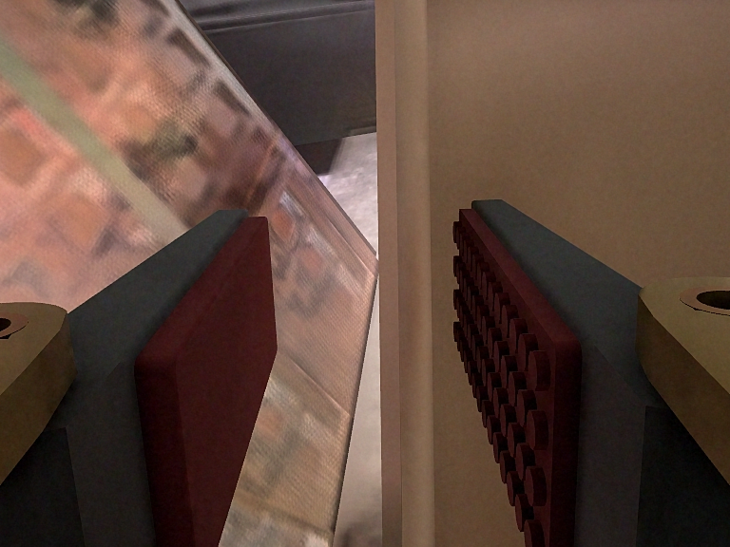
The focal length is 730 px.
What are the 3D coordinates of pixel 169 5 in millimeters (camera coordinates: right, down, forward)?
(-72, -99, 268)

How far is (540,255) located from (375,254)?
282mm

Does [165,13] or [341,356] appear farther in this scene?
[341,356]

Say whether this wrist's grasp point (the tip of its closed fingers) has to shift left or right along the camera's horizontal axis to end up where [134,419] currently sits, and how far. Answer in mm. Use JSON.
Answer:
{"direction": "left", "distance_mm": 17}

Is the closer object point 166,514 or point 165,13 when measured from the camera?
point 166,514

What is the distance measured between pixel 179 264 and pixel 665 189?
3.99 inches

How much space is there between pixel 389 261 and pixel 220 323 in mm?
22

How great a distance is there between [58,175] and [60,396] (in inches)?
6.90

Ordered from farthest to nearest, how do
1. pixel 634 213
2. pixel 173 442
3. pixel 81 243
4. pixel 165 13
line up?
pixel 165 13, pixel 81 243, pixel 634 213, pixel 173 442

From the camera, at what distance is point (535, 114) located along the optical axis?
15.0 centimetres

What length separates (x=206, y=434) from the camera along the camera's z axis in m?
0.063

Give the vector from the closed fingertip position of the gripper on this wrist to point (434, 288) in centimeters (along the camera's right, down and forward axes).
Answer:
(1.5, 0.1, 4.7)

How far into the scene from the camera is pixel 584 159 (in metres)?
0.146

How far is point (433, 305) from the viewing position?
0.156m

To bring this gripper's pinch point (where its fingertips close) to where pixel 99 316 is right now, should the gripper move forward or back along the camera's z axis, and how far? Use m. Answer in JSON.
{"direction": "back", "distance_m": 0.047}

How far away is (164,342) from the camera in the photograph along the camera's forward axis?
58 mm

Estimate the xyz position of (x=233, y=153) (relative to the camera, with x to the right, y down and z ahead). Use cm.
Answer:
(-5.0, -4.5, 27.5)

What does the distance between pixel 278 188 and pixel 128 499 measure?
0.248 meters

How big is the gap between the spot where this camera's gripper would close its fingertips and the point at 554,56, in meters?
0.073

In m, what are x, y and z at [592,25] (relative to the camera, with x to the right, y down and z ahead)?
(0.046, -0.050, 0.147)

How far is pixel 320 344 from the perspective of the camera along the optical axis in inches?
11.34

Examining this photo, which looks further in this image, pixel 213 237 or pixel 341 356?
pixel 341 356

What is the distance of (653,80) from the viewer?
0.143 meters

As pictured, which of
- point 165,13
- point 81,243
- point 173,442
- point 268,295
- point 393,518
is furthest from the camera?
point 165,13

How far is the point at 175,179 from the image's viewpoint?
0.797 ft

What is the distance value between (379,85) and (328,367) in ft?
0.697

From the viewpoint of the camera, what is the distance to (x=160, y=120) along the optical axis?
0.805ft
